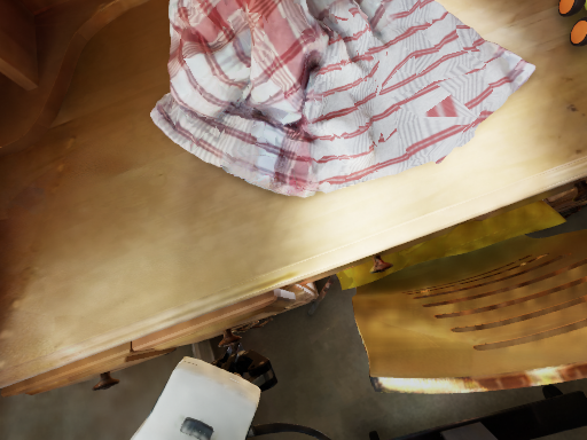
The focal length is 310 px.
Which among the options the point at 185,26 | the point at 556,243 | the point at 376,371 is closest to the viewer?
the point at 376,371

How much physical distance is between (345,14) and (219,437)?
0.38 meters

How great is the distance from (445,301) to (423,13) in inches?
13.52

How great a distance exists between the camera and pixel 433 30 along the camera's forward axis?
1.133 ft

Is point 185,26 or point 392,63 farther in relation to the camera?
point 392,63

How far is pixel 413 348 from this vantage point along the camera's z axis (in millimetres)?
284

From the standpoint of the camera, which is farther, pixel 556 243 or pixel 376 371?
pixel 556 243

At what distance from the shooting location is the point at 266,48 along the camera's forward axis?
256mm

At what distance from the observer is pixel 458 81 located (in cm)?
33.8

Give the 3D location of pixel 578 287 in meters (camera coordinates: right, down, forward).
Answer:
(0.305, 0.072, 0.333)

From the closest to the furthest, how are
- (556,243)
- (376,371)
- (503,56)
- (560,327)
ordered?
(376,371), (560,327), (503,56), (556,243)

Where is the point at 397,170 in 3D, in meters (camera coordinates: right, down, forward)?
(0.109, -0.052, 0.326)

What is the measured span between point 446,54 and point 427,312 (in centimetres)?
29.5

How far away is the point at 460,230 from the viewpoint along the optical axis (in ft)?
1.75

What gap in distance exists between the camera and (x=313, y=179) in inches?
12.67

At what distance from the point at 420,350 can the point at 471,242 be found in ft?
1.07

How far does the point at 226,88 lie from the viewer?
1.001 feet

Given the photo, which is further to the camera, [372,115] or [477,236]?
[477,236]

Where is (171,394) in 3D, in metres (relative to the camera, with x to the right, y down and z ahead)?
(-0.081, 0.116, 0.206)

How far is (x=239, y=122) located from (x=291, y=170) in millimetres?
78

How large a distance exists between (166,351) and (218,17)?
1.427 feet

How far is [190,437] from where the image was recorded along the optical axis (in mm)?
202

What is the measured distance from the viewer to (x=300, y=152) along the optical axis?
1.093 ft
